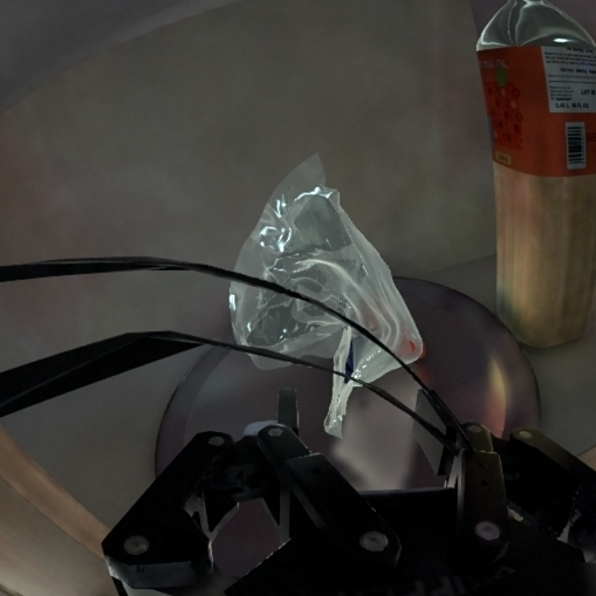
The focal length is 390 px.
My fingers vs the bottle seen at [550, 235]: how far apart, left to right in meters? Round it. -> Something like 0.15 meters right.
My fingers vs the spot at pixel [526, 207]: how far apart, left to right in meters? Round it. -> Something like 0.14 meters right.
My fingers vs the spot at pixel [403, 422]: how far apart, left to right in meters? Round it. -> Something like 0.05 meters right.
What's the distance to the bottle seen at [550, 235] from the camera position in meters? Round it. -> Estimated at 0.22 meters.
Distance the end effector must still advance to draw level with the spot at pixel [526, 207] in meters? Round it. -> Still 0.09 meters.
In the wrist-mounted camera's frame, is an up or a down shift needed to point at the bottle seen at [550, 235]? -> Head up to aim at the bottle seen at [550, 235].
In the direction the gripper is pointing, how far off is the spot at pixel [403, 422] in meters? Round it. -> 0.07 meters.
